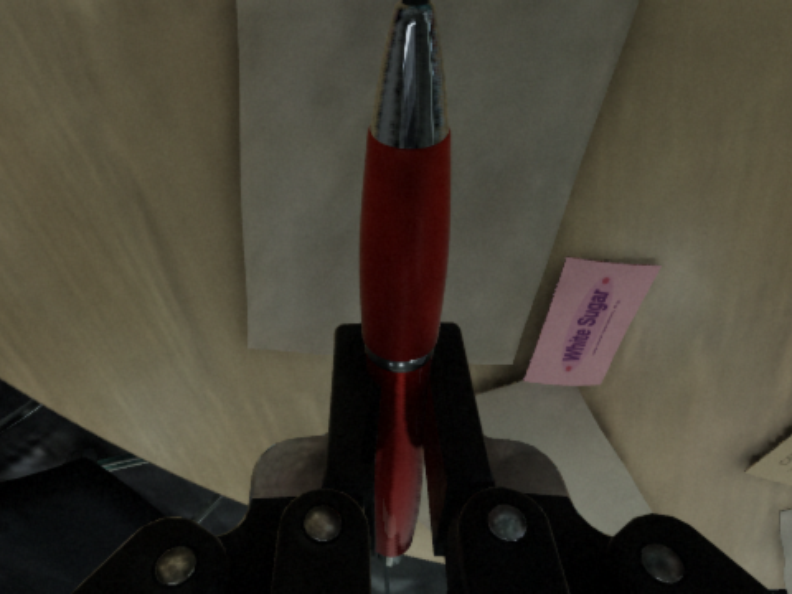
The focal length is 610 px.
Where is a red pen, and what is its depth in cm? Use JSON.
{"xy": [418, 212], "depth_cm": 7.7}
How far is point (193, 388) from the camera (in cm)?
26.2
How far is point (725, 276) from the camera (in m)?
0.224
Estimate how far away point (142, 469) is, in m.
1.520
